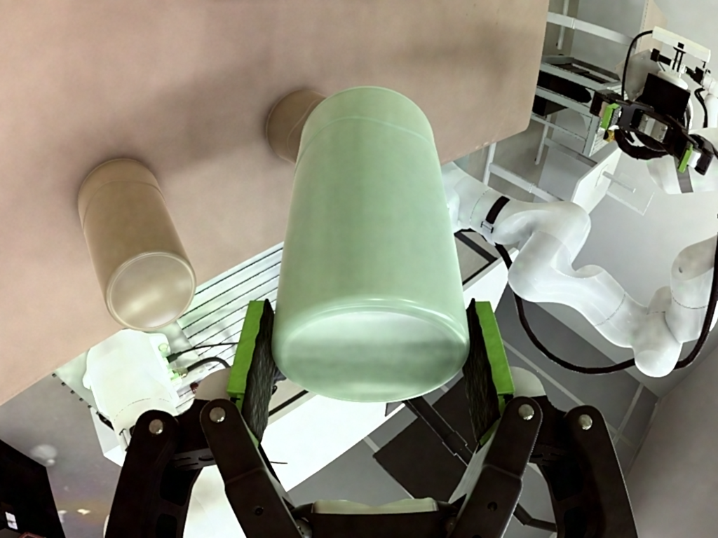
* **remaining stroke from fingertips to the brown cup at 117,246 (metres):** 0.063
* **the brown cup at 117,246 left-right relation to gripper:** left
